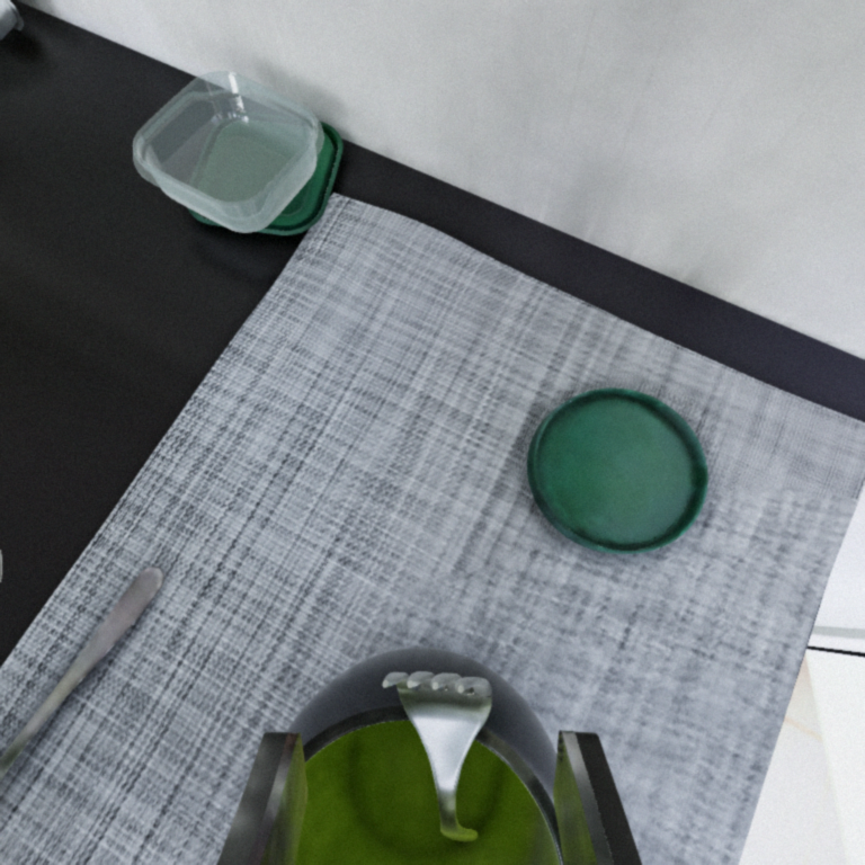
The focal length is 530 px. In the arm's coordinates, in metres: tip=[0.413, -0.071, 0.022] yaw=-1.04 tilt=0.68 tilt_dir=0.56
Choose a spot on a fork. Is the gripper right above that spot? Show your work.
Fork: at (425, 701)
Spot straight below the gripper: (433, 720)
Error right in the image ≈ -0.001 m
Error up in the image ≈ 0.005 m
Image right, in the arm's axes = (cos(yaw), sin(yaw)) = (cos(-1.04), sin(-1.04)) = (0.506, -0.862)
Image up, in the arm's axes = (-sin(yaw), cos(yaw)) = (0.862, 0.506)
Move = error right · image right + error up · image up = -0.001 · (0.506, -0.862) + 0.005 · (0.862, 0.506) = (0.004, 0.003) m
New position = tip + move = (0.413, -0.071) + (0.004, 0.003) = (0.417, -0.068) m
Length of the move = √(0.004² + 0.003²) = 0.005 m
Lined up (within 0.02 m)? 0.005 < 0.02, so yes
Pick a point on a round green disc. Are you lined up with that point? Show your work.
Round green disc: at (634, 500)
Spot straight below the gripper: (433, 720)
Error right in the image ≈ 0.099 m
Error up in the image ≈ 0.078 m
Image right, in the arm's axes = (cos(yaw), sin(yaw)) = (cos(-1.04), sin(-1.04)) = (0.506, -0.862)
Image up, in the arm's axes = (-sin(yaw), cos(yaw)) = (0.862, 0.506)
Move = error right · image right + error up · image up = 0.099 · (0.506, -0.862) + 0.078 · (0.862, 0.506) = (0.117, -0.046) m
New position = tip + move = (0.413, -0.071) + (0.117, -0.046) = (0.530, -0.117) m
Length of the move = √(0.117² + (-0.046)²) = 0.126 m
Lined up (within 0.02 m)? 0.126 ≥ 0.02, so no
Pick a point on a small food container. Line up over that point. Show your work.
Small food container: at (229, 118)
Spot straight below the gripper: (433, 720)
Error right in the image ≈ -0.133 m
Error up in the image ≈ 0.323 m
Image right, in the arm's axes = (cos(yaw), sin(yaw)) = (cos(-1.04), sin(-1.04)) = (0.506, -0.862)
Image up, in the arm's axes = (-sin(yaw), cos(yaw)) = (0.862, 0.506)
Move = error right · image right + error up · image up = -0.133 · (0.506, -0.862) + 0.323 · (0.862, 0.506) = (0.211, 0.278) m
New position = tip + move = (0.413, -0.071) + (0.211, 0.278) = (0.624, 0.207) m
Length of the move = √(0.211² + 0.278²) = 0.349 m
Lined up before the move (within 0.02 m)? 0.349 ≥ 0.02, so no
